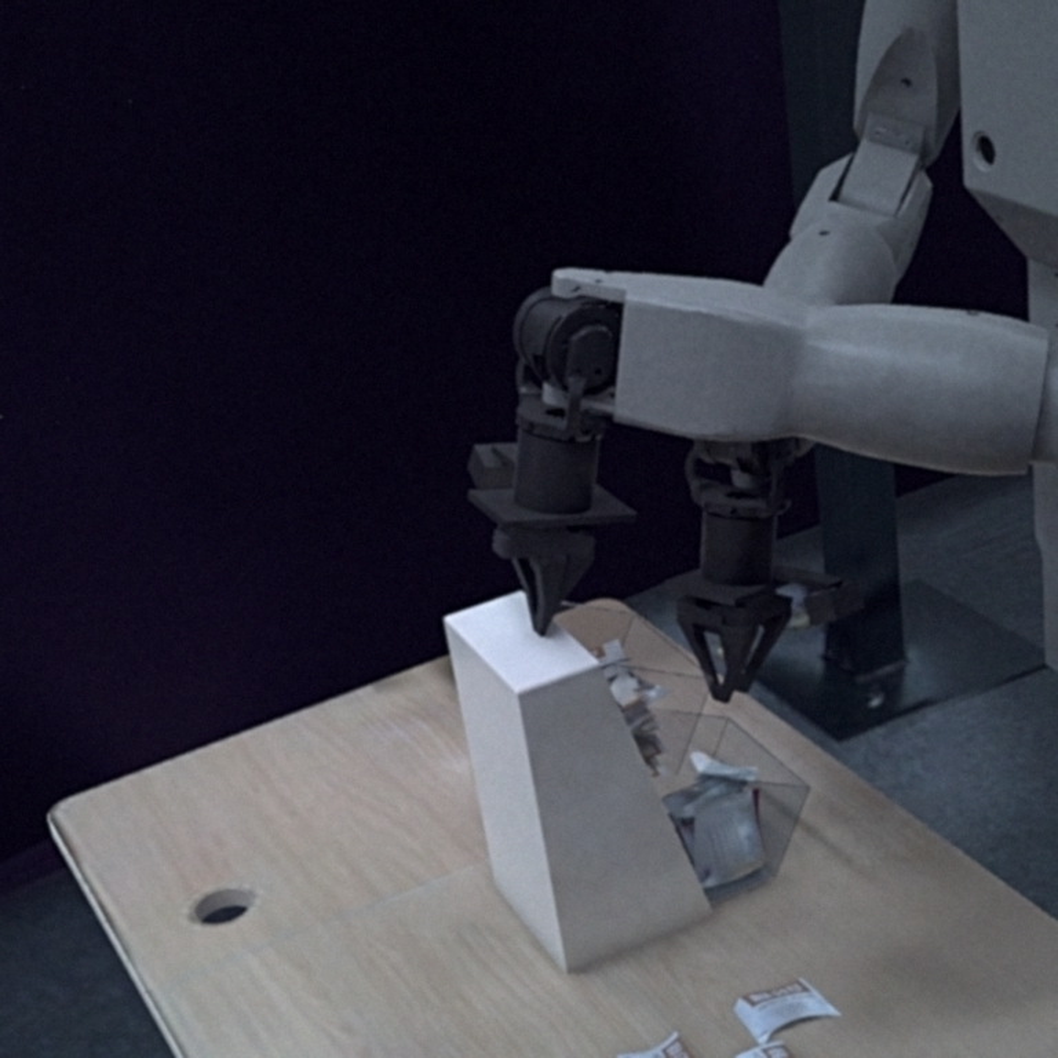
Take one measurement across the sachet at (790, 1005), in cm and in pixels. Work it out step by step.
Real size ≈ 6.0 cm
Opposite edges: (745, 1023), (819, 994)
Size in the image = √((819 − 745)² + (1023 − 994)²) = 79 px
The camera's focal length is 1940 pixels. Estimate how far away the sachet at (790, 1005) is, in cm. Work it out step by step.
Distance = focal length × real size ÷ size in the image = 1940 × 6.0 ÷ 79 = 147.3 cm
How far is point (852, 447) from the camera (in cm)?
128.7
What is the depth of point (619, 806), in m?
1.416
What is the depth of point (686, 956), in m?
1.453
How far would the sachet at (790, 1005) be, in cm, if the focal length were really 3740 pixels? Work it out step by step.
Distance = focal length × real size ÷ size in the image = 3740 × 6.0 ÷ 79 = 284.1 cm
